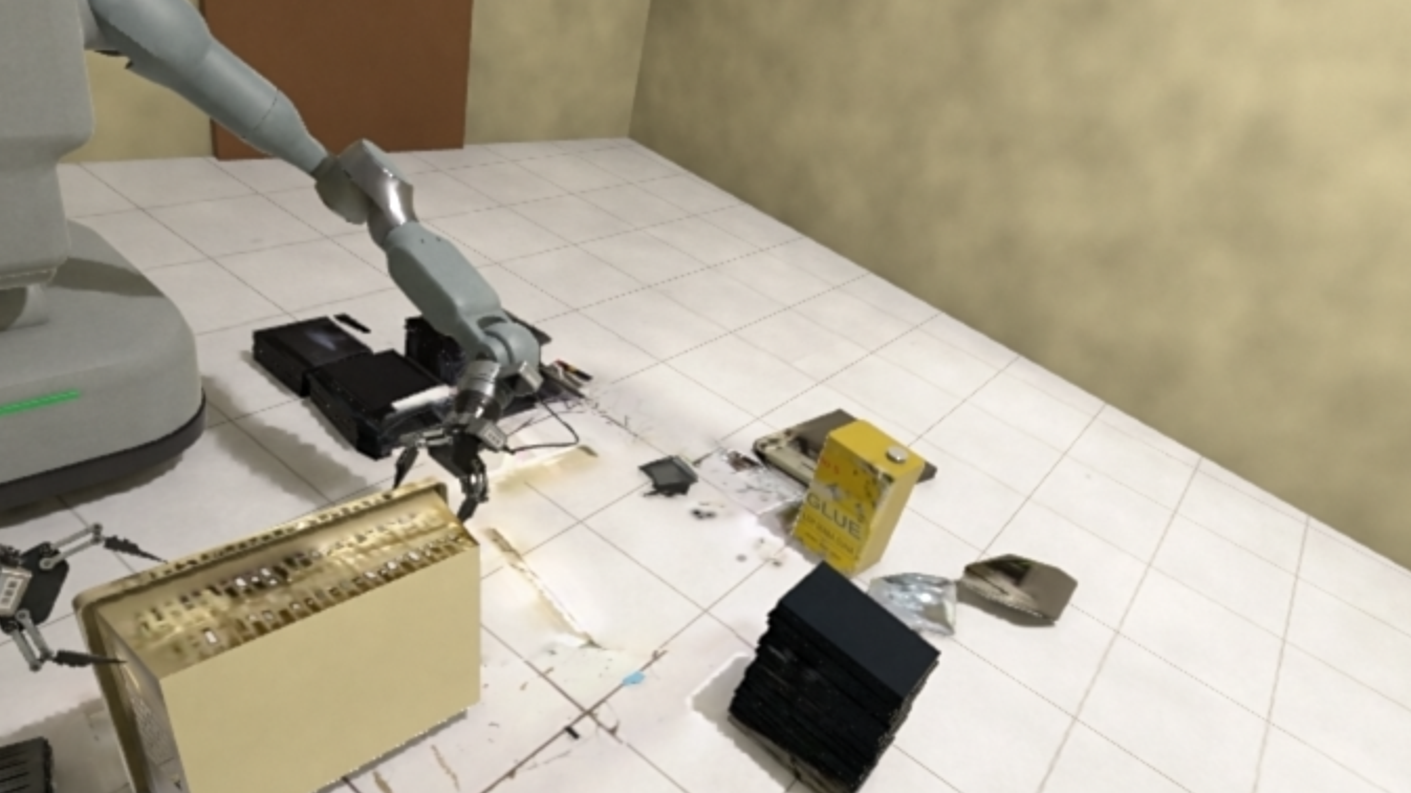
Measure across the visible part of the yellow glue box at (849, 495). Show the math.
Real size ≈ 18.2 cm
Edges: (811, 478), (899, 518)
Size in the image = √((899 − 811)² + (518 − 478)²) = 97 px
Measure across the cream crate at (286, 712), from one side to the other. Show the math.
Real size ≈ 32.0 cm
Edges: (261, 532), (341, 775)
Size in the image = √((341 − 261)² + (775 − 532)²) = 256 px
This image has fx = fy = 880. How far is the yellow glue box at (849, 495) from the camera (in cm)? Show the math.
Depth = focal length × real size / size in the image = 880 × 18.2 / 97 = 165.1 cm
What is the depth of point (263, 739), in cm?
98.7
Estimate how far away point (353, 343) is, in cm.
181.9
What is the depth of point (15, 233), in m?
1.091
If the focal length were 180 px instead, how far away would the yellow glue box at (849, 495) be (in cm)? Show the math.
Depth = focal length × real size / size in the image = 180 × 18.2 / 97 = 33.8 cm
